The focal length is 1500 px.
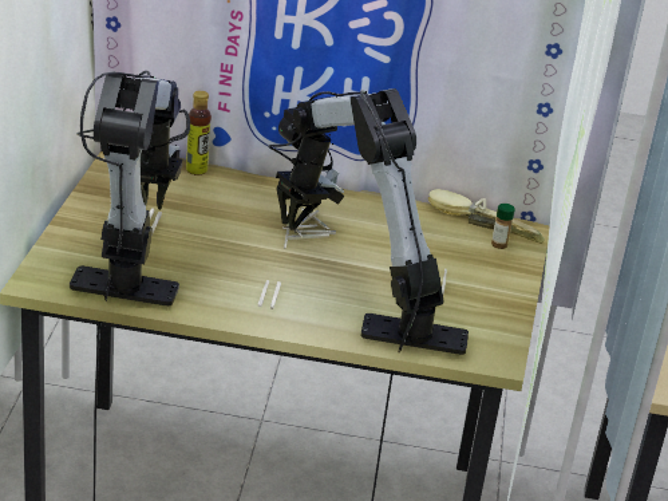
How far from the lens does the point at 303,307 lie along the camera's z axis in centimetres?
288.7

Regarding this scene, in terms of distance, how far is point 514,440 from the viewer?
3.77m

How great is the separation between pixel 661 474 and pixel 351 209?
1.13m

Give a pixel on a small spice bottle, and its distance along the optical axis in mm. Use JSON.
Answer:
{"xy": [501, 236], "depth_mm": 3110}

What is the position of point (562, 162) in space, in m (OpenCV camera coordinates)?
(0.412, -0.158, 2.697)

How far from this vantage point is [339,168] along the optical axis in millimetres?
3248

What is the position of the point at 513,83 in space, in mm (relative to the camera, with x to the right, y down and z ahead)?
(367, -341, 3068)

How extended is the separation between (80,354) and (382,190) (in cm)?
139.9

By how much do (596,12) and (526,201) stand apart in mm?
777

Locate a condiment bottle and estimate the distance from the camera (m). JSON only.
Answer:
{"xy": [201, 144], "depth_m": 3.211}

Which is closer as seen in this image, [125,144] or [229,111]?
[125,144]

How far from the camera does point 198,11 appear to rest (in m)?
3.12

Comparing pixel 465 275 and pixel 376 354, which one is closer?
pixel 376 354

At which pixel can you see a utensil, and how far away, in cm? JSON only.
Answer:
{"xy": [438, 197], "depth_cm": 321.9}

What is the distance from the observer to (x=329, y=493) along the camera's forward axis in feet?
11.62

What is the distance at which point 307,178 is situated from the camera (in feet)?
9.86

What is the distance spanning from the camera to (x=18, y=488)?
3.46 m

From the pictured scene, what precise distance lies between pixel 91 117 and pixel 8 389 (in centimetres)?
86.8

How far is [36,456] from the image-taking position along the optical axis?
309.2 cm

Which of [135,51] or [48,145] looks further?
[135,51]
